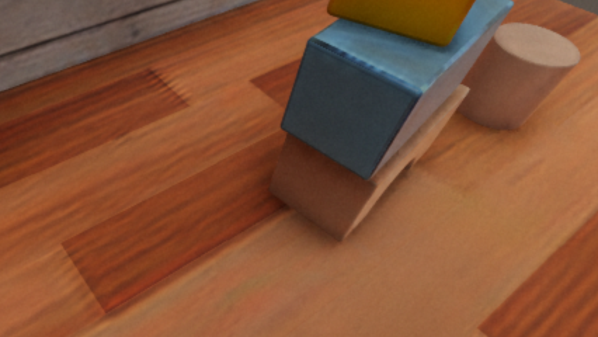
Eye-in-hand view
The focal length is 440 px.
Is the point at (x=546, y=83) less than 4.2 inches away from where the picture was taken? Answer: Nope
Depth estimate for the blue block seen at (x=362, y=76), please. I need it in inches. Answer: 4
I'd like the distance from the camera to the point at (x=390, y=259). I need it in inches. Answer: 6
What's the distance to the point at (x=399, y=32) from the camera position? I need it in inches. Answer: 5
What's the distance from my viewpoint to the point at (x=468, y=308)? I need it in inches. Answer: 6
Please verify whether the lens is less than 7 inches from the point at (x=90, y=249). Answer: Yep
